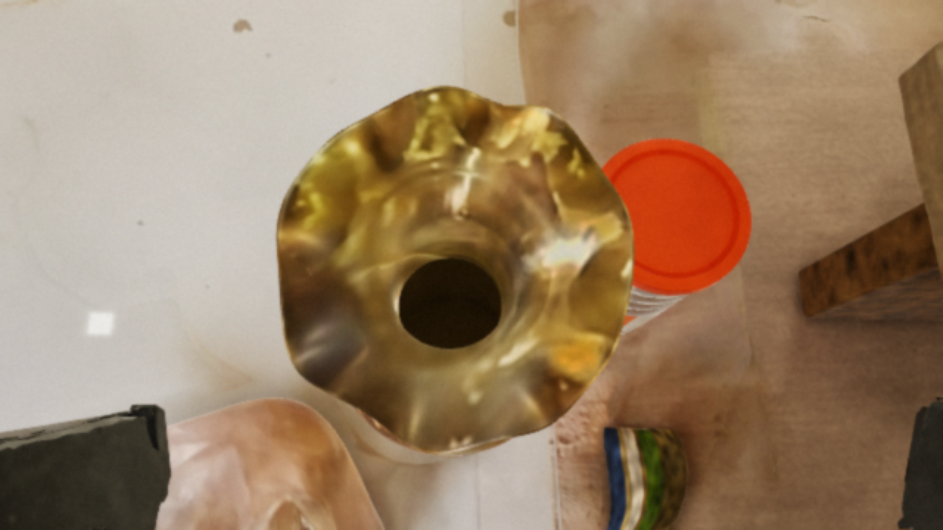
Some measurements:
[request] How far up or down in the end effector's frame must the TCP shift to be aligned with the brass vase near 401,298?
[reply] 3.7 inches down
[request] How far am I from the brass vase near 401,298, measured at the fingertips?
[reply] roughly 12.9 inches
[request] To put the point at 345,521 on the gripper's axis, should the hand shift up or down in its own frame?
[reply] down
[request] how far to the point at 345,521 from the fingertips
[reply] roughly 14.7 inches
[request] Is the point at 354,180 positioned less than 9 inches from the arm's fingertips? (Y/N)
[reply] Y
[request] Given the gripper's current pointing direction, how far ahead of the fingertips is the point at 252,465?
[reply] roughly 11.5 inches
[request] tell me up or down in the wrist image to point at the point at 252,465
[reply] down
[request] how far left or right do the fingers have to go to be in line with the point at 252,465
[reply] 5.5 inches left
